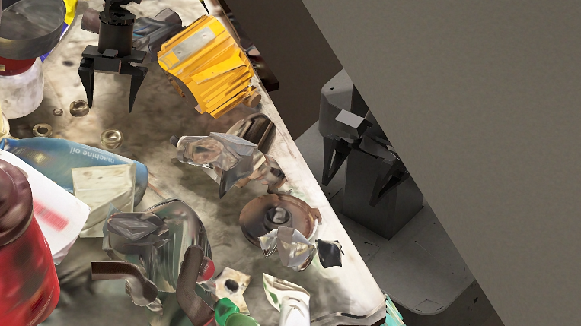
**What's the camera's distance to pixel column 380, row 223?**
about 4.64 m

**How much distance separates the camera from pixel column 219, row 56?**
about 4.07 m

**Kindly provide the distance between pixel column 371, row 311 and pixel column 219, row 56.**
about 0.55 m

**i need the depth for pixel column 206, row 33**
about 4.08 m

